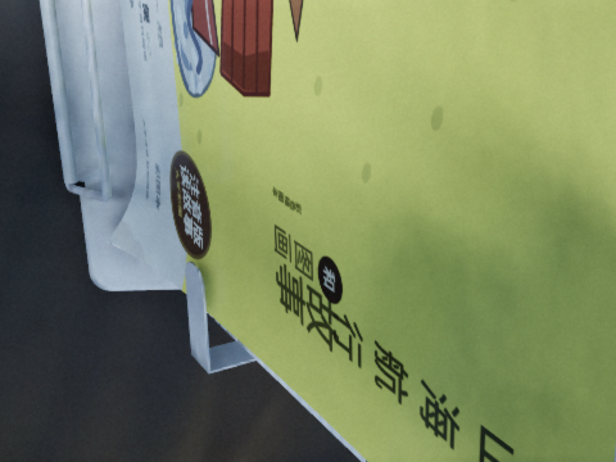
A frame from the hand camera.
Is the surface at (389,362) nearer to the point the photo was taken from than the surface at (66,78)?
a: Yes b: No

a

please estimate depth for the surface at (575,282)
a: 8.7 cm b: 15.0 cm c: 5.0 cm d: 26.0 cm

b

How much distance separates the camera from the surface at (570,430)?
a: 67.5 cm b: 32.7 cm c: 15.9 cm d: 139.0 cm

c

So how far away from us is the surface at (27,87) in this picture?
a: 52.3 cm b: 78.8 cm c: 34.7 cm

c

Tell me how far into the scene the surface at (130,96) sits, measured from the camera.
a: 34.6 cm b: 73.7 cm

a

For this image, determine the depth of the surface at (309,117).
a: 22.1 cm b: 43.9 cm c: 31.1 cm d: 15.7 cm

a

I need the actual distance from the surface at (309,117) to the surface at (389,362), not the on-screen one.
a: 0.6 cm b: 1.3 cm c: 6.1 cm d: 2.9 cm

c

